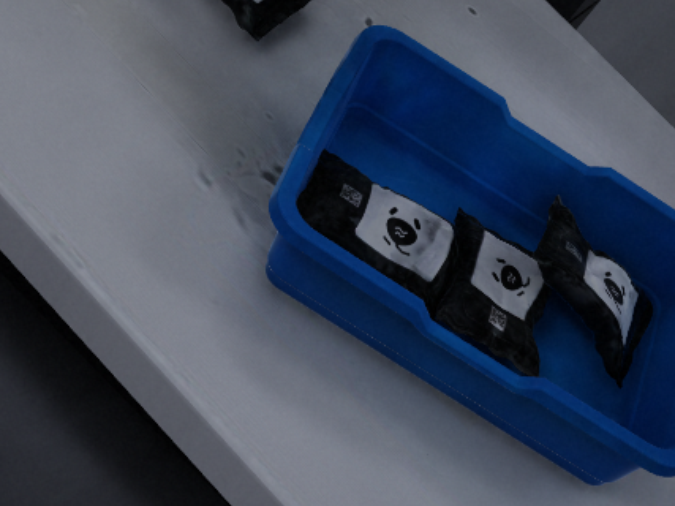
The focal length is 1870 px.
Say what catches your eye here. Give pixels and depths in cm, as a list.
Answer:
- black packet [508,298]: 127.6 cm

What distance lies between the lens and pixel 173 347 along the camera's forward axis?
1.152 m

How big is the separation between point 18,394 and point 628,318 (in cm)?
87.7

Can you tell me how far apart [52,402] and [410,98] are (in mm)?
820

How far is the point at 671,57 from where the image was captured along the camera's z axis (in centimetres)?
299.7

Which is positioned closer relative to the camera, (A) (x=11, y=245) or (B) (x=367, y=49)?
(A) (x=11, y=245)

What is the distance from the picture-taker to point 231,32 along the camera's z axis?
1.354 m

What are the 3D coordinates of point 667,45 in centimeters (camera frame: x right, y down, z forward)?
(53.3, -33.5, 301.5)

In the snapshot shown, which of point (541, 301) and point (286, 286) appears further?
point (541, 301)

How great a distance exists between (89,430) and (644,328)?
83.5cm

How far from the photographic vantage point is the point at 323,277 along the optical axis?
118.7 centimetres

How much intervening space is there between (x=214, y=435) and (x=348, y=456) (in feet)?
0.296

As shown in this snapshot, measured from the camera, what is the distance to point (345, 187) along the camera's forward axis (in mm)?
1262

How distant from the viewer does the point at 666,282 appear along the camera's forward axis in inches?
53.82

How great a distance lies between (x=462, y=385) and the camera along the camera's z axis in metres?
1.214

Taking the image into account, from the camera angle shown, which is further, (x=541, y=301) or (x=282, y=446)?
(x=541, y=301)

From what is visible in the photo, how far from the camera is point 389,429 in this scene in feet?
3.929

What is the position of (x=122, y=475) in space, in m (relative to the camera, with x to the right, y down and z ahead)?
(-0.230, 0.237, 2.009)
